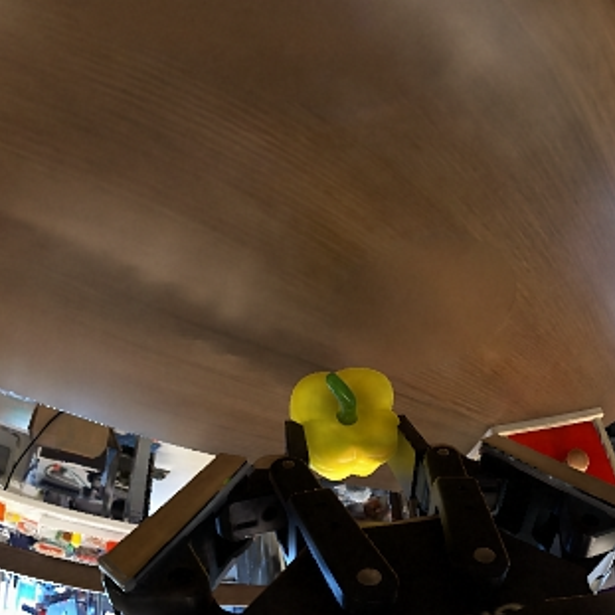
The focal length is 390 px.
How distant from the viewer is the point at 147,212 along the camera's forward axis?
145mm

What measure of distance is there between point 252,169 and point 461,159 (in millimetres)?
81

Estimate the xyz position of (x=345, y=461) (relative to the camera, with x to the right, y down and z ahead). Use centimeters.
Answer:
(1.5, 5.9, 14.2)

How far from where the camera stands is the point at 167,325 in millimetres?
194

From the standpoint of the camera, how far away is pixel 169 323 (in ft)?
0.632

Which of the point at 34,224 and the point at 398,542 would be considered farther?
the point at 34,224

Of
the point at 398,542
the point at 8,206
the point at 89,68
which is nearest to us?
the point at 398,542

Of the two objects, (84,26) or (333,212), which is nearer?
(84,26)

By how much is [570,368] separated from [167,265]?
29.5cm

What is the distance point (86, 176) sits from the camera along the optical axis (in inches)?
5.09

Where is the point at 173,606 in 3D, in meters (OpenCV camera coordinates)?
(-0.026, 0.059, 0.058)

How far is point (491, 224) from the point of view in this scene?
0.533 feet

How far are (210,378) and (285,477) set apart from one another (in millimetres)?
135

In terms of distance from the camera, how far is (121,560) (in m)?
0.062

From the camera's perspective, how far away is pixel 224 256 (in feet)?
0.544

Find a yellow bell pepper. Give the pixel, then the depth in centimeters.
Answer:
(356,426), 15.1 centimeters

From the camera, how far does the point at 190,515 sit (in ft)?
0.267

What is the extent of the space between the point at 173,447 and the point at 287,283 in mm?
1959
